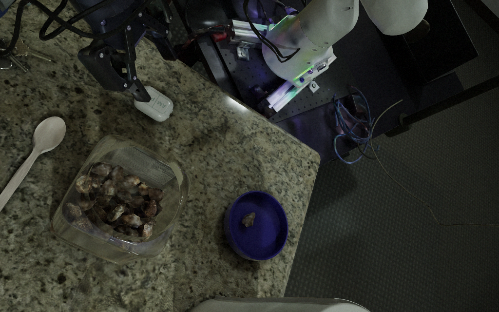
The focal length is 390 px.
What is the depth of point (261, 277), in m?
0.653
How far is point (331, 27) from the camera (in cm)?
86.6
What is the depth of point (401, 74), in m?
1.455
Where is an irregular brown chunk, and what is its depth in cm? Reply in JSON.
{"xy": [119, 210], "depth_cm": 50.5}
